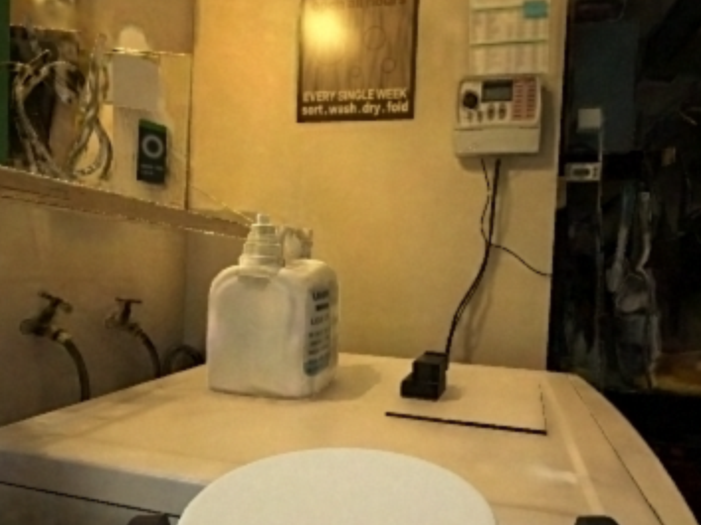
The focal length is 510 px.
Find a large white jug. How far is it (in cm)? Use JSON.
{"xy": [248, 306], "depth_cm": 72.1}
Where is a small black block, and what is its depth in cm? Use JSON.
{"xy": [432, 377], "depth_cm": 75.3}
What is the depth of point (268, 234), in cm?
73.1
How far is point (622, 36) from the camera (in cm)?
128.7
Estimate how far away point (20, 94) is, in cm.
59.7
